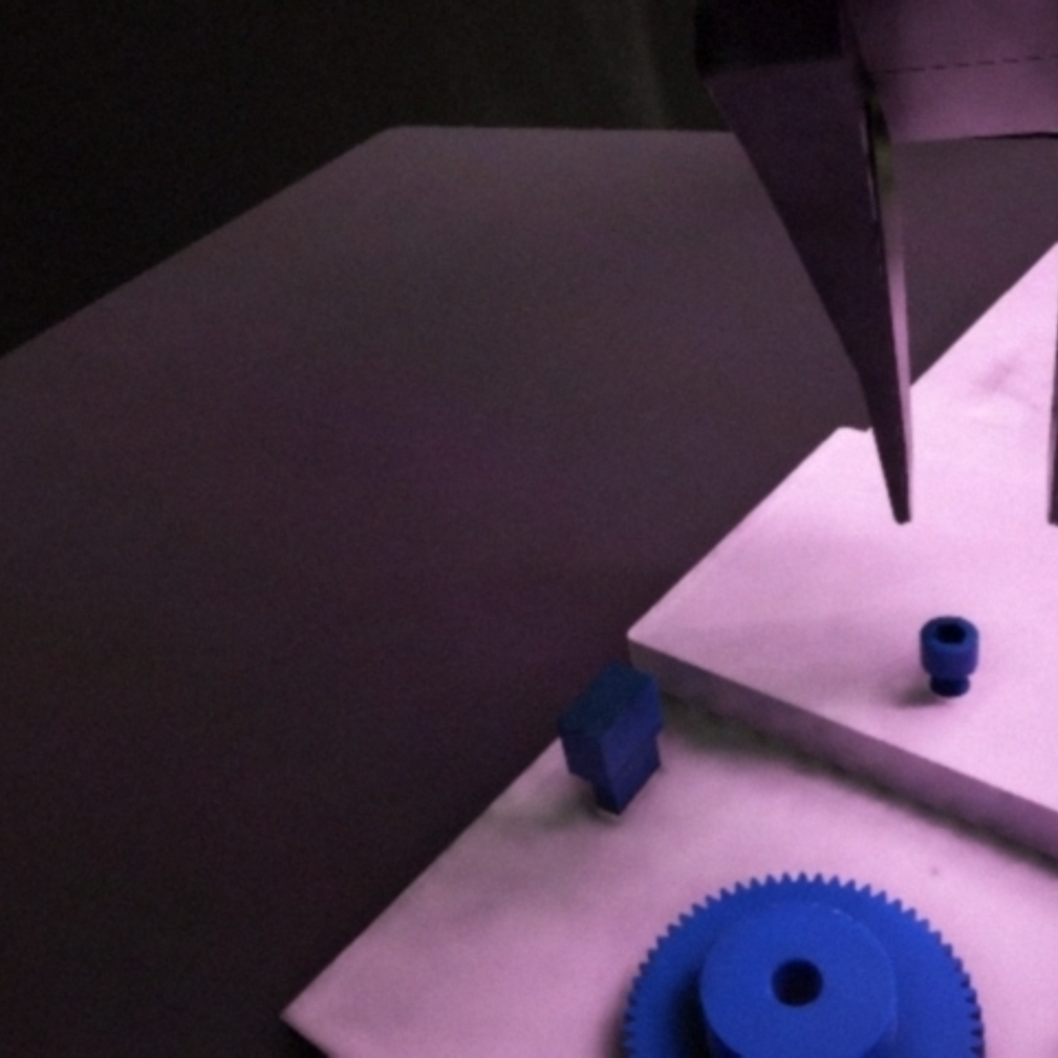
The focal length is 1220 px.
Please give distance of the blue block at pixel (x=591, y=724) from the small blue fastener at pixel (x=946, y=666).
Answer: Approx. 0.076 m
Let me know the length of the small blue fastener.
Answer: Approx. 0.018 m
In the real world, how wide is the small blue fastener?
Answer: Approx. 0.012 m
